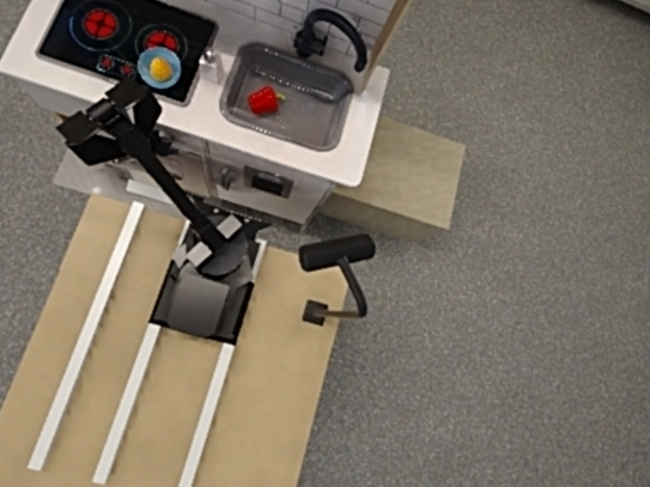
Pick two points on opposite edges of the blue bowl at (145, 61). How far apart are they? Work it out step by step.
Actual size ≈ 8.5 cm
Edges: (144, 52), (175, 83)
Apparent size = √((175 - 144)² + (83 - 52)²) = 44 px
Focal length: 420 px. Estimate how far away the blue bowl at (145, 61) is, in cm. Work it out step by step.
Distance = focal length × actual size / apparent size = 420 × 8.5 / 44 = 81.1 cm
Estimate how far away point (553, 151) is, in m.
1.683
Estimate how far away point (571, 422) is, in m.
1.479
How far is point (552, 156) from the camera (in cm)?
167.6
